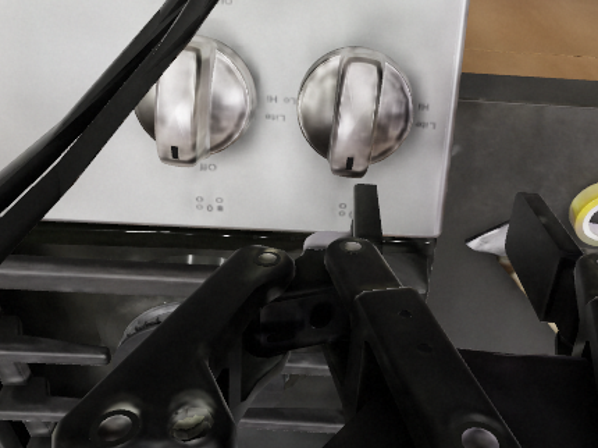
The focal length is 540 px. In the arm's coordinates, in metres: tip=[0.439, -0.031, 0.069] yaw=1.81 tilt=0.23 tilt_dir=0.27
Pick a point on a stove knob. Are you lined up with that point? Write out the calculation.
Stove knob: at (353, 91)
Where the gripper would land: (417, 87)
Offset right in the image ≈ -0.029 m
Offset up in the image ≈ 0.013 m
Image right, in the arm's axes = (cos(yaw), sin(yaw)) = (cos(1.81), sin(1.81)) = (-0.237, 0.972)
Image up, in the arm's axes = (-sin(yaw), cos(yaw)) = (-0.972, -0.237)
Move = offset right × image right + offset up × image up = -0.029 × (-0.237, 0.972) + 0.013 × (-0.972, -0.237) = (-0.006, -0.031) m
Target = tip + move = (0.439, -0.031) + (-0.006, -0.031) = (0.433, -0.062) m
Length of the move = √((-0.006)² + (-0.031)²) = 0.032 m
Lined up (within 0.02 m)? 0.032 ≥ 0.02, so no
